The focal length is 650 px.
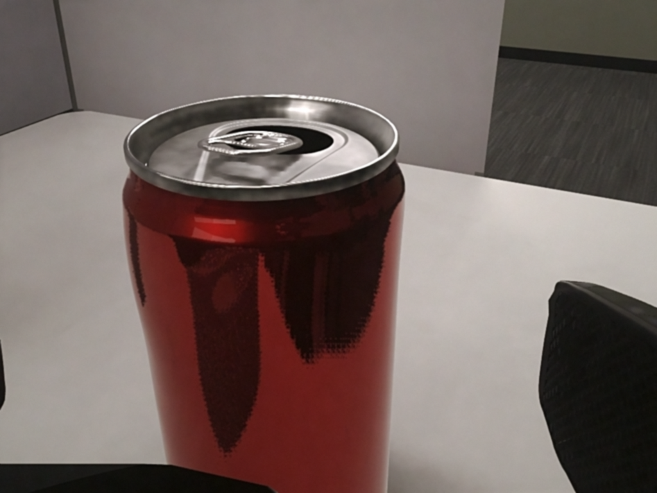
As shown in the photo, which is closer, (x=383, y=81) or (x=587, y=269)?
(x=587, y=269)

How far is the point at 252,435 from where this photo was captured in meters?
0.13

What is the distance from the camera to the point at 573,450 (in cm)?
9.6

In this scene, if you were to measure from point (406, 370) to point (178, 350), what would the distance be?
0.600 feet

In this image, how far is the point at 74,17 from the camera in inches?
23.32

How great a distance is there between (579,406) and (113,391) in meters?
0.23

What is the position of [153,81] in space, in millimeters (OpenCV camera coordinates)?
(-156, -147, 586)

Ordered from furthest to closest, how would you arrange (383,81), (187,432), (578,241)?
(383,81)
(578,241)
(187,432)

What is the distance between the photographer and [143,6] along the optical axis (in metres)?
0.56

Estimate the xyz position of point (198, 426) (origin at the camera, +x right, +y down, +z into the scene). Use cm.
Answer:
(-2.7, 3.7, 13.5)

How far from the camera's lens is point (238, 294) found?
0.12 m

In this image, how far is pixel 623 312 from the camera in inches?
3.31

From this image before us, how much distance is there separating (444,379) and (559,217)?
0.19 meters

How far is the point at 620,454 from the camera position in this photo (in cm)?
8.3

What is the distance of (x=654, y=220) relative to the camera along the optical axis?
426 millimetres

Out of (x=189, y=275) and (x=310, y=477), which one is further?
(x=310, y=477)

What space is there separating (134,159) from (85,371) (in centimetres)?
20.4
